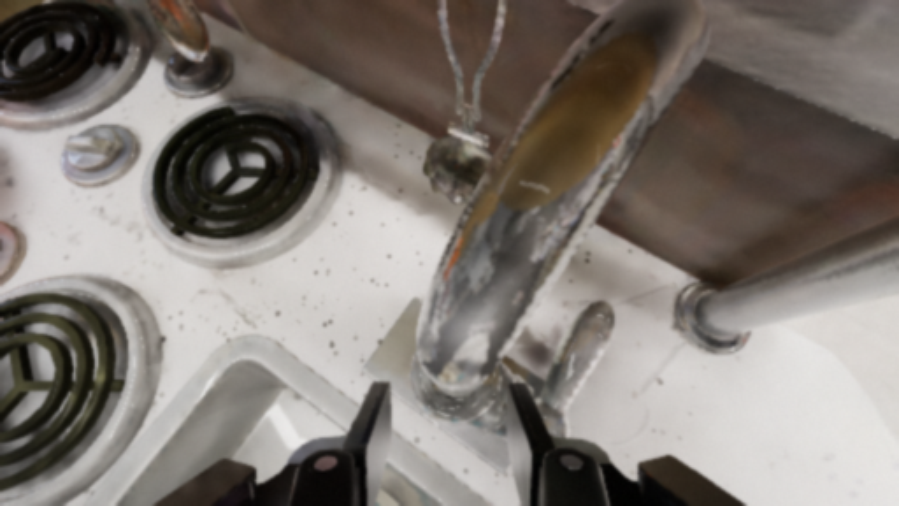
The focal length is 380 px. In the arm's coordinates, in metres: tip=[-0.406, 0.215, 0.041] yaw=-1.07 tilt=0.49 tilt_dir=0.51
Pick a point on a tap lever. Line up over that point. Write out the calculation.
Tap lever: pixel (575, 366)
Going straight down, the gripper lands at: (449, 408)
Gap right in the image ≈ 0.056 m
Gap up in the image ≈ 0.017 m
Image right, in the arm's axes = (cos(yaw), sin(yaw)) = (cos(-1.07), sin(-1.07)) = (0.480, -0.877)
Image up, in the arm's axes = (-sin(yaw), cos(yaw)) = (0.877, 0.480)
Move = gap right * image right + gap up * image up = 0.056 * (0.480, -0.877) + 0.017 * (0.877, 0.480) = (0.042, -0.041) m
Target = tip + move = (-0.406, 0.215) + (0.042, -0.041) = (-0.364, 0.174) m
Length of the move = sqrt(0.042^2 + (-0.041)^2) = 0.059 m
Lined up already (within 0.02 m)? 0.059 >= 0.02, so no
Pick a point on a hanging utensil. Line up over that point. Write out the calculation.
Hanging utensil: pixel (457, 151)
Going straight down, the gripper lands at: (449, 408)
Gap right in the image ≈ 0.004 m
Gap up in the image ≈ 0.113 m
Image right, in the arm's axes = (cos(yaw), sin(yaw)) = (cos(-1.07), sin(-1.07)) = (0.480, -0.877)
Image up, in the arm's axes = (-sin(yaw), cos(yaw)) = (0.877, 0.480)
Move = gap right * image right + gap up * image up = 0.004 * (0.480, -0.877) + 0.113 * (0.877, 0.480) = (0.101, 0.051) m
Target = tip + move = (-0.406, 0.215) + (0.101, 0.051) = (-0.305, 0.266) m
Length of the move = sqrt(0.101^2 + 0.051^2) = 0.113 m
Lined up already (within 0.02 m)? 0.113 >= 0.02, so no
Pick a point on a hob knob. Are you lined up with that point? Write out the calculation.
Hob knob: pixel (88, 151)
Going straight down, the gripper lands at: (449, 408)
Gap right in the image ≈ -0.252 m
Gap up in the image ≈ 0.165 m
Image right, in the arm's axes = (cos(yaw), sin(yaw)) = (cos(-1.07), sin(-1.07)) = (0.480, -0.877)
Image up, in the arm's axes = (-sin(yaw), cos(yaw)) = (0.877, 0.480)
Move = gap right * image right + gap up * image up = -0.252 * (0.480, -0.877) + 0.165 * (0.877, 0.480) = (0.024, 0.300) m
Target = tip + move = (-0.406, 0.215) + (0.024, 0.300) = (-0.382, 0.515) m
Length of the move = sqrt(0.024^2 + 0.300^2) = 0.301 m
Lined up (within 0.02 m)? 0.301 >= 0.02, so no
